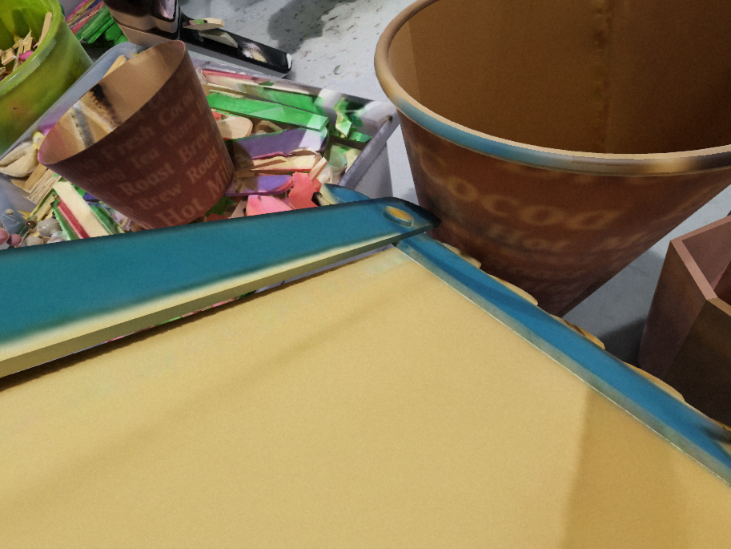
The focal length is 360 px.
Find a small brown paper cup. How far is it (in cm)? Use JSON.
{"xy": [148, 127], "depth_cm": 12.6}
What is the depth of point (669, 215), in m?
0.066
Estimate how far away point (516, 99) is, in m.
0.127
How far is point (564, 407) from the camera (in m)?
0.054
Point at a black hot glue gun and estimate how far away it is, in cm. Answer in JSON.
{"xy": [151, 7], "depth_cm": 20.8}
